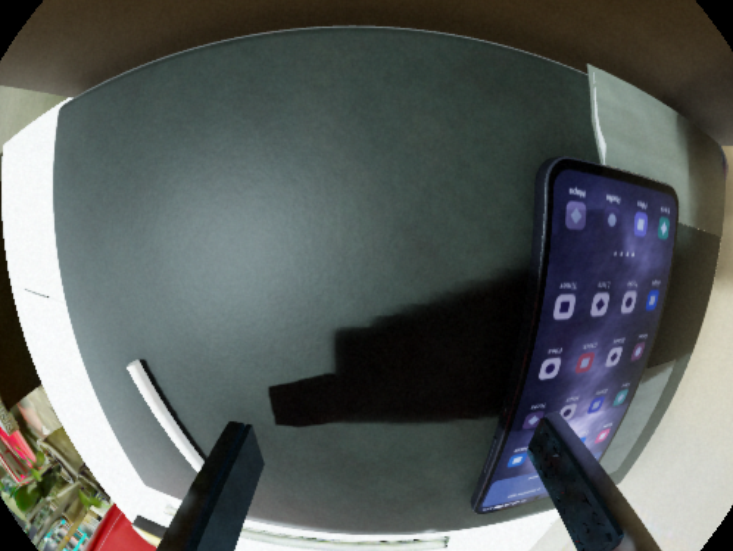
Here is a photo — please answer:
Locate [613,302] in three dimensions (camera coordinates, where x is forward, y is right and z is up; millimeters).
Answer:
(79, 87, -9)

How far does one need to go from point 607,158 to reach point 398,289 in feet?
0.29

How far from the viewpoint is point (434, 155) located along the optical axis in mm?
78

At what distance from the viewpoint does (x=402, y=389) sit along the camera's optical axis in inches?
3.82

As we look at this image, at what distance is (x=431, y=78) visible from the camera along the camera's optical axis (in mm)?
72

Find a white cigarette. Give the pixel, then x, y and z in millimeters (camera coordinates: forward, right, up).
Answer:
[168,422], at (100, -89, -65)

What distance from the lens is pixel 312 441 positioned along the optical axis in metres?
0.10

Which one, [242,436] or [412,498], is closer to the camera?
[242,436]

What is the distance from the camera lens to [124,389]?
0.10 metres

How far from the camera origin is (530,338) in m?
0.08

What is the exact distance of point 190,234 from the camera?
84 millimetres

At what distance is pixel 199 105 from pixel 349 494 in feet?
0.56

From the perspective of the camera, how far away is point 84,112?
0.07 metres

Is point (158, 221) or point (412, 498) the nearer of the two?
point (158, 221)

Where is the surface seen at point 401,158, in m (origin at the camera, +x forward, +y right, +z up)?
(0.078, 0.010, 0.033)

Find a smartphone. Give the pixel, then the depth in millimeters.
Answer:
(604, 296), 78 millimeters

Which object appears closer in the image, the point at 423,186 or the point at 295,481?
the point at 423,186

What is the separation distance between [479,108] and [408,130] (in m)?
0.02

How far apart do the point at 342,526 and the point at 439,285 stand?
0.15m
